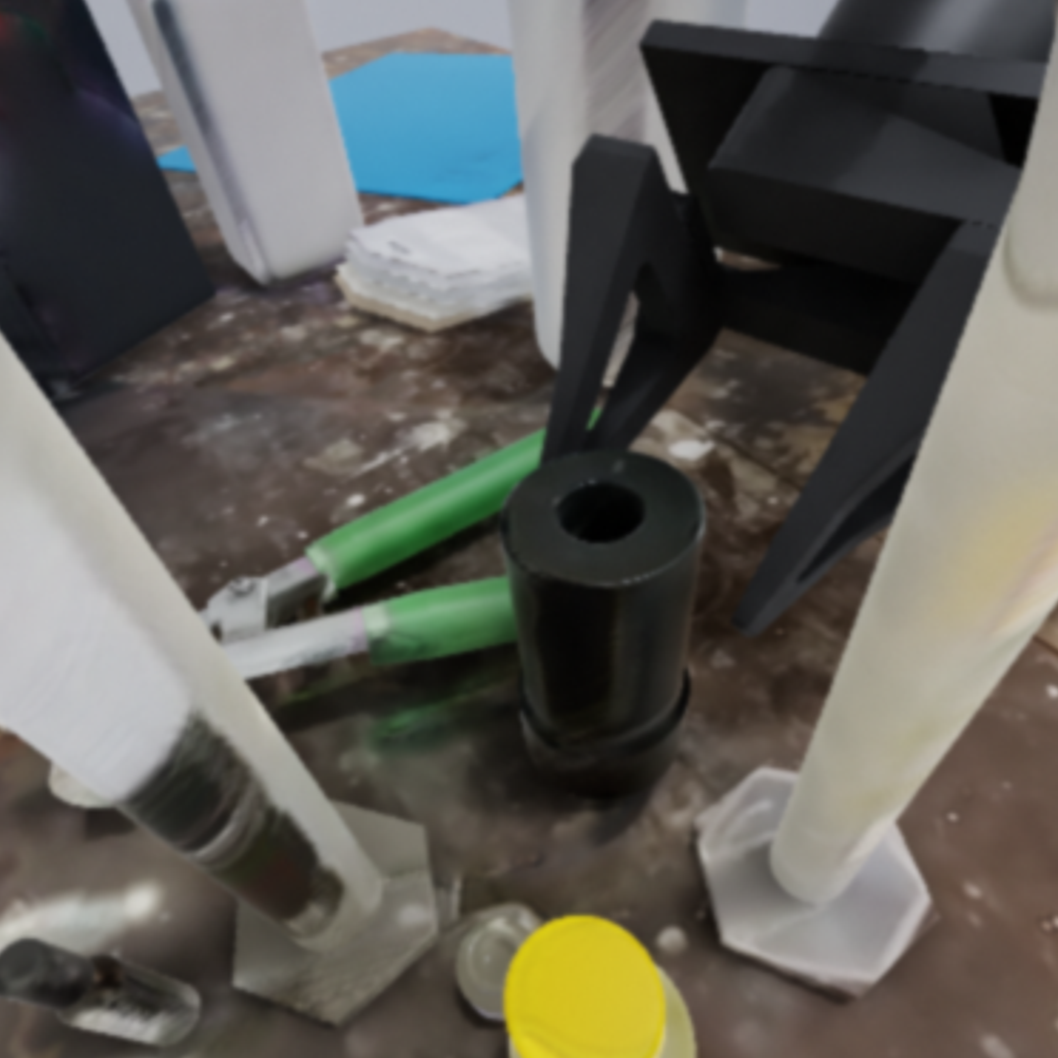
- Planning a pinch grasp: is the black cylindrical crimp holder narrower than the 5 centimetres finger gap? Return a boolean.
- true
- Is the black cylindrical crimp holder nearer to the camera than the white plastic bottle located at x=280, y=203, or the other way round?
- the black cylindrical crimp holder
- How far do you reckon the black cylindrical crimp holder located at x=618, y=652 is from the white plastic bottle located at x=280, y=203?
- 35.8 centimetres
